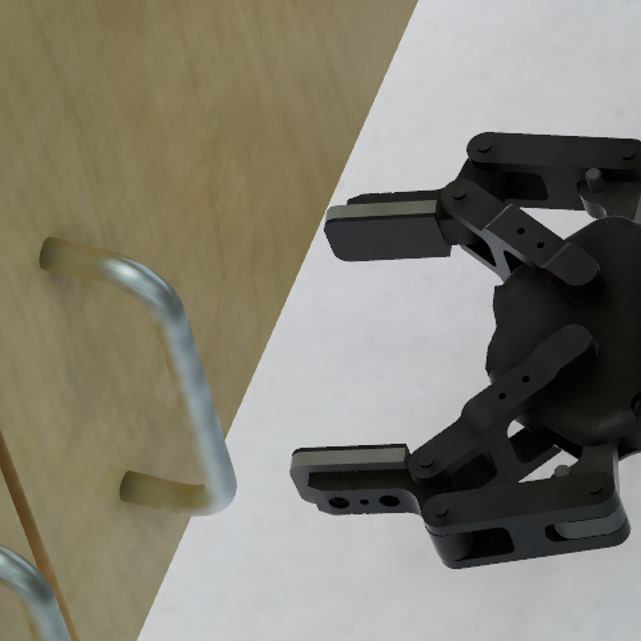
**Question:** What's the z-distance of point 388,61 from the camera?
**Answer:** 4.3 feet.

**Question:** what depth is point 425,537 at
**Answer:** 5.3 feet.

**Question:** is point 360,104 closer than 8 feet to the camera
(Y/N)
**Answer:** Y.

**Question:** Taking 2 feet as the threshold, is point 504,597 beyond it from the camera? (Y/N)
**Answer:** Y.

**Question:** Nearer to camera: point 85,365, or point 381,164?
**Answer:** Point 85,365.

